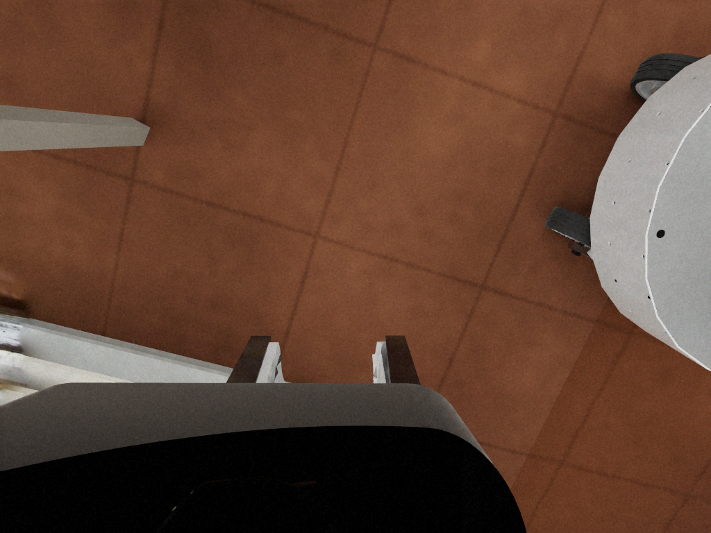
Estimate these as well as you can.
Prompt: Please tell me the depth of the spot at pixel [678, 39] as seen from the camera. Give it in centimeters.
Response: 87.8 cm

Prompt: what is distance between the spot at pixel [378, 66] and the spot at pixel [590, 378]
Give it in centimeters.
Response: 90.2 cm

Prompt: What's the depth to the spot at pixel [378, 66] (centimeters)?
Response: 86.6 cm

Prompt: How far would I have to move to get from the spot at pixel [526, 199] to the spot at pixel [654, 440] in a straight line (centimeters)?
Response: 76.8 cm

